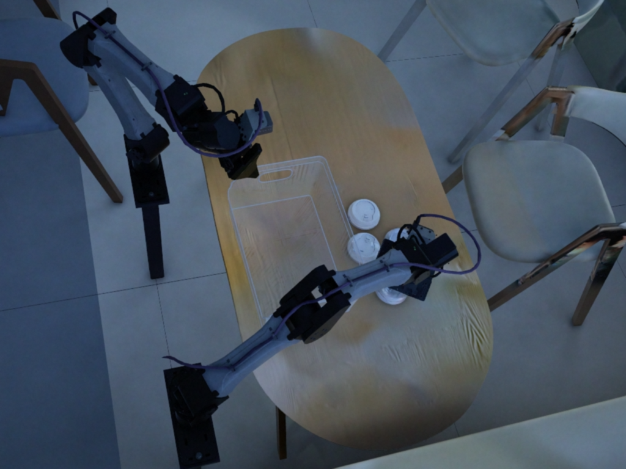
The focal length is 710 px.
Distance, the spot at pixel <456, 242> to the chair located at <530, 26>?
[A] 167 cm [B] 262 cm [C] 107 cm
-> [C] 107 cm
I'd like to know which is nearer the camera: the chair located at <530, 26> or the white lid located at <362, 210>.
[A] the white lid [B] the chair
-> [A] the white lid
Length of the straight line joining the white lid located at <362, 210> and the spot at pixel <449, 130>?
[A] 179 cm [B] 67 cm [C] 110 cm
-> [C] 110 cm
What's the z-distance of the spot at pixel <0, 352> from the camera?
[A] 114 cm [B] 205 cm
-> [B] 205 cm
